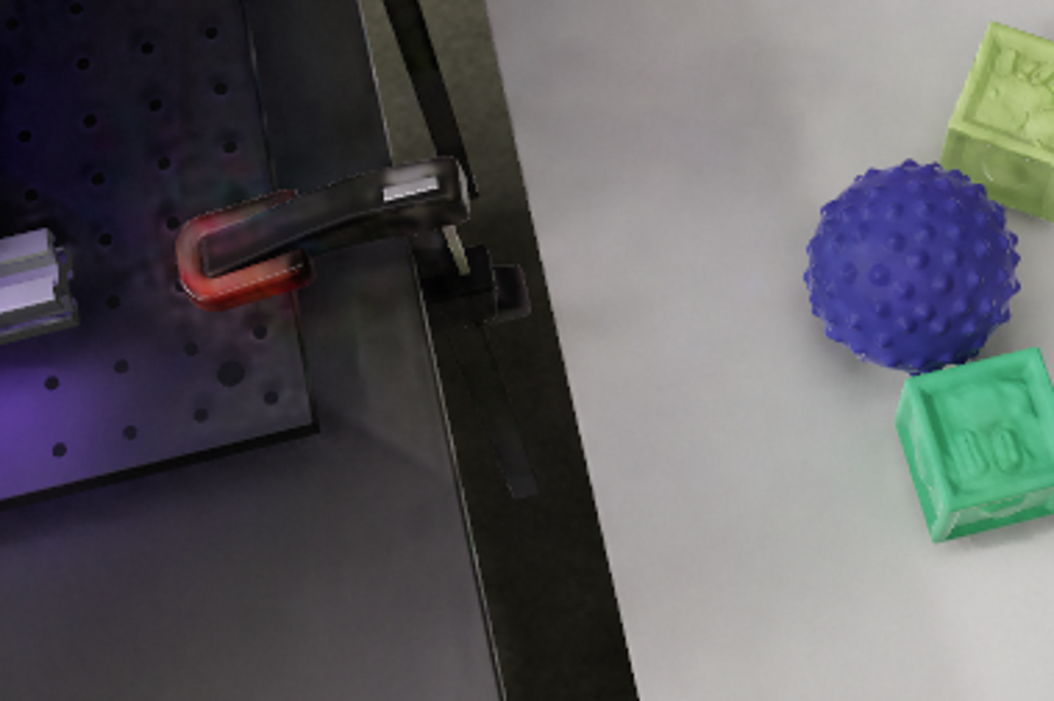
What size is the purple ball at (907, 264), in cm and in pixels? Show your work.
Real size ≈ 8.0 cm
Edge pixels: (814, 233), (1012, 299)
Apparent size = √((1012 - 814)² + (299 - 233)²) = 209 px
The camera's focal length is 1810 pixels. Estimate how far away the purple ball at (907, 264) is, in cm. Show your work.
Depth = focal length × real size / apparent size = 1810 × 8.0 / 209 = 69.3 cm
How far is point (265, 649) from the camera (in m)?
0.614
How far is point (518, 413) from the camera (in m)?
1.417
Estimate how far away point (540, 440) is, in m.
1.407
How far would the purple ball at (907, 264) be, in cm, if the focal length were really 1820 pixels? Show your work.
Depth = focal length × real size / apparent size = 1820 × 8.0 / 209 = 69.7 cm
